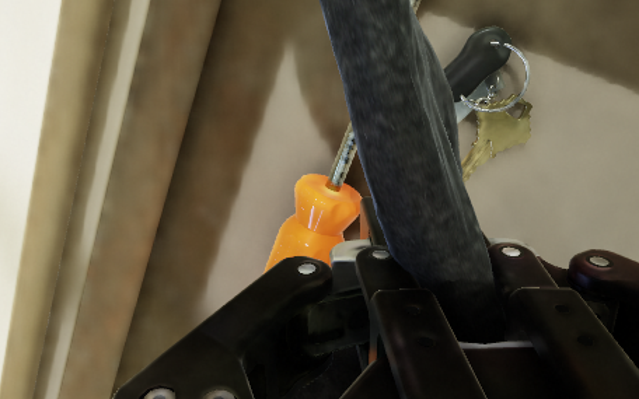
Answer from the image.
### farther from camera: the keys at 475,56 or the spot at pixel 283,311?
keys at 475,56

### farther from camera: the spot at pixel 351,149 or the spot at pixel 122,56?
spot at pixel 351,149

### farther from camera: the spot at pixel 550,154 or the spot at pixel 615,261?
spot at pixel 550,154

